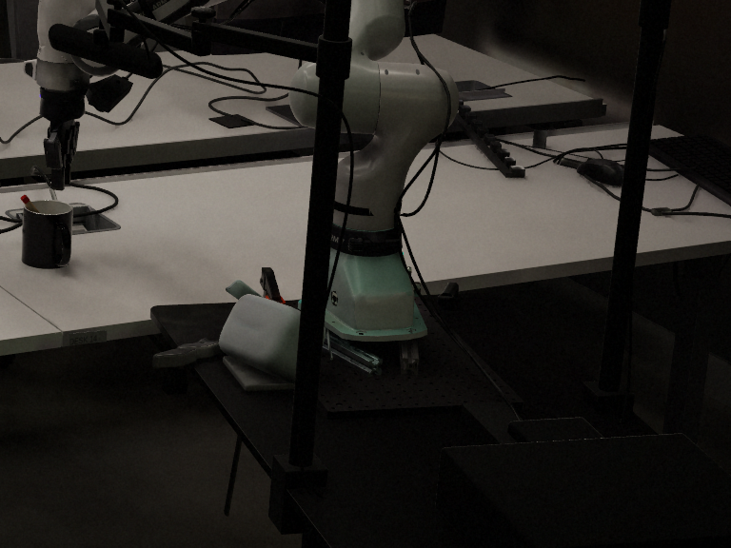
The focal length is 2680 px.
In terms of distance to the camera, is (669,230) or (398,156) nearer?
(398,156)

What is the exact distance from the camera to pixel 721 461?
586.2 cm

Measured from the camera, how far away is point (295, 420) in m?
3.586

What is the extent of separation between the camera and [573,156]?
212.02 inches

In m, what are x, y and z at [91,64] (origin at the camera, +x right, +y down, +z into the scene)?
(-0.439, -0.337, 4.292)

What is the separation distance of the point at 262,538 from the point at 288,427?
1522mm

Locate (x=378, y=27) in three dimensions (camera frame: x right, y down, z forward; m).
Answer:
(0.019, -0.373, 4.042)

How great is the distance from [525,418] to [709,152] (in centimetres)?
163.4

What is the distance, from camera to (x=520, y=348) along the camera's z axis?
4184 mm

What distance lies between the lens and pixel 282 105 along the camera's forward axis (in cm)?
556.5

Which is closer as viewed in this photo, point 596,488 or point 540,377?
point 596,488

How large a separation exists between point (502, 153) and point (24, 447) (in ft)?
3.942

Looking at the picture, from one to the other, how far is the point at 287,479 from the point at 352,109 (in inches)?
25.74

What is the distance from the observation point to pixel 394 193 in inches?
158.98

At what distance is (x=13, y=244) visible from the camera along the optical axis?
457.3cm

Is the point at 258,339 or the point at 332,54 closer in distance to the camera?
the point at 332,54

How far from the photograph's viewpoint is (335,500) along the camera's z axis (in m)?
3.568
